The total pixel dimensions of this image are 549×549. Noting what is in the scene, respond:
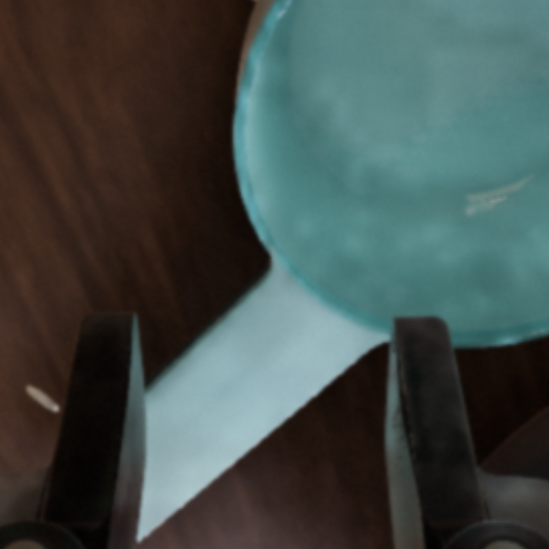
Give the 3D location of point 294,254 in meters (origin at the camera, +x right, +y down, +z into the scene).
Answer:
(0.003, -0.003, 0.230)

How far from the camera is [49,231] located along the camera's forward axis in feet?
0.824

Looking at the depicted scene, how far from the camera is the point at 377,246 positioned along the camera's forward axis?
25.0 centimetres

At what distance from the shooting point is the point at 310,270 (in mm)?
231

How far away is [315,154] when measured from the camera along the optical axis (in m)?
0.248

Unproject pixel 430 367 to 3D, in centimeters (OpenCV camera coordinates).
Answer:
(1.8, 1.0, 16.0)

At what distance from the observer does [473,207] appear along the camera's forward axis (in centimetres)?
25.7

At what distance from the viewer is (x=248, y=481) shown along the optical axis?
0.286 meters

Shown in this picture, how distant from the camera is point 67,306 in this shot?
25.9 centimetres

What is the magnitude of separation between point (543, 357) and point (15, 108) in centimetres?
11.7

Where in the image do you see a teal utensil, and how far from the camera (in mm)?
(406,41), 240 mm

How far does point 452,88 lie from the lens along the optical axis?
24.5 centimetres
